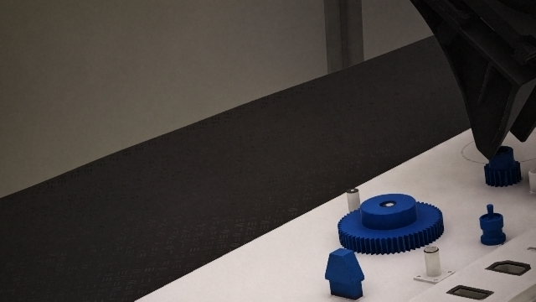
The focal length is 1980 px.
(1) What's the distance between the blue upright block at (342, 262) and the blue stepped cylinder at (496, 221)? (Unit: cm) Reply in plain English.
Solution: ~10.4 centimetres
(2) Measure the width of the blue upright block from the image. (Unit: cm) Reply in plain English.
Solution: Approximately 2.2 centimetres.
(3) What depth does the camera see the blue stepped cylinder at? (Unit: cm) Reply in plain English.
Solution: Maybe 113.5 centimetres.
